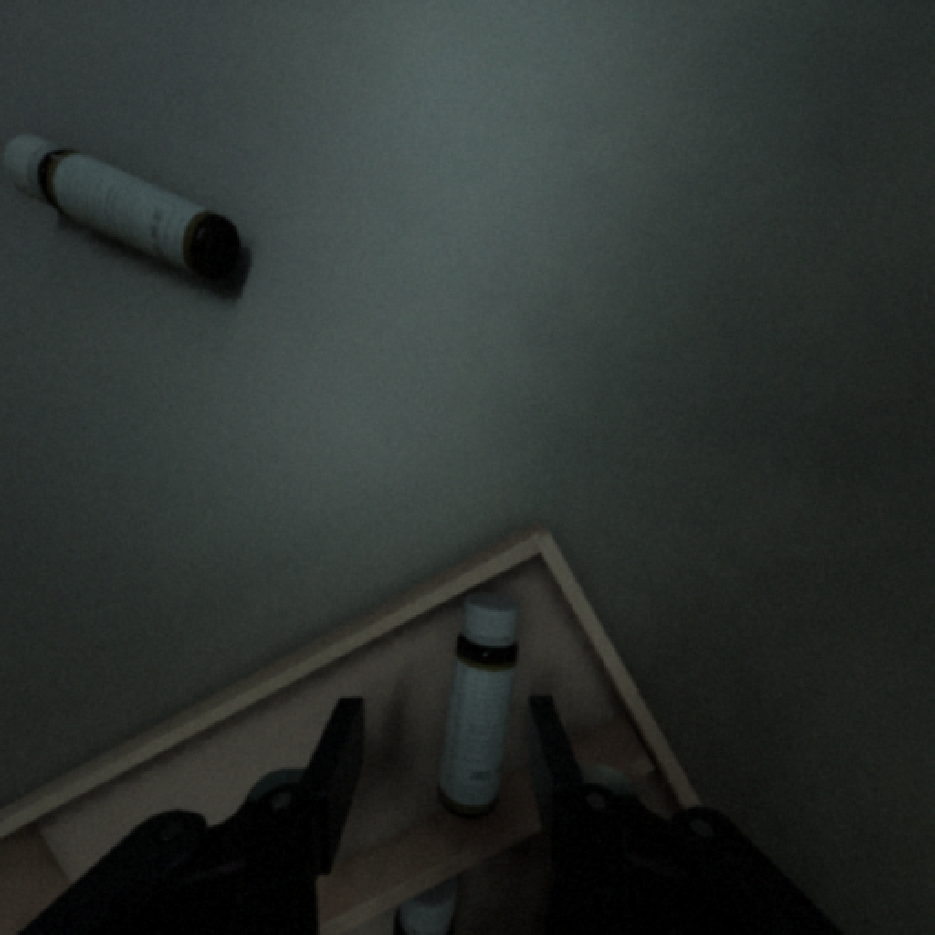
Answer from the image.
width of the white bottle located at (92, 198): 2.3 cm
